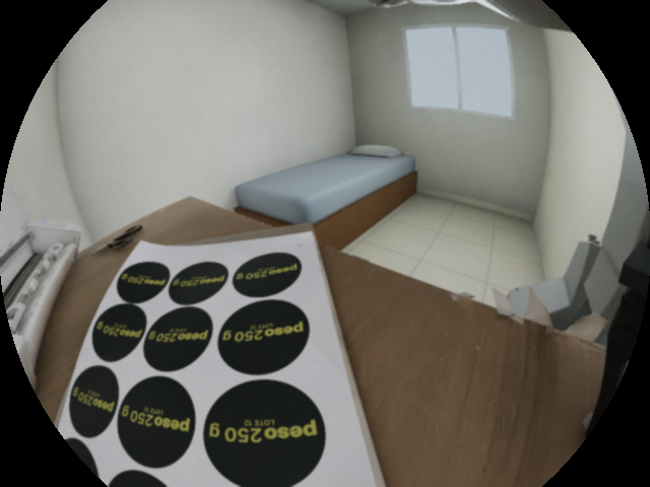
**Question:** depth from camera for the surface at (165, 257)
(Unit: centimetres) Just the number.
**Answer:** 20.4

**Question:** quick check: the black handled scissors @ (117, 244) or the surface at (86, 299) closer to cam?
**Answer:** surface at (86, 299)

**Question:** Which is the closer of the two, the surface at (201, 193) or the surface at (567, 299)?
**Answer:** surface at (567, 299)

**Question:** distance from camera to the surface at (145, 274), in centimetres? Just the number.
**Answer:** 17.5

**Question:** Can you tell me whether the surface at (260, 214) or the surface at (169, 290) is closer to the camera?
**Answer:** surface at (169, 290)

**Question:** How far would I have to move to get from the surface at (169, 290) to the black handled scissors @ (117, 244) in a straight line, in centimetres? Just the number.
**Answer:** 23.9

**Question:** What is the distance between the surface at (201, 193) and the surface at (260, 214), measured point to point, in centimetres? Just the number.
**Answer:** 54.0

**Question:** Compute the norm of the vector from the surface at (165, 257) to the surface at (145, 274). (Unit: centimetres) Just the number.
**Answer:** 3.3

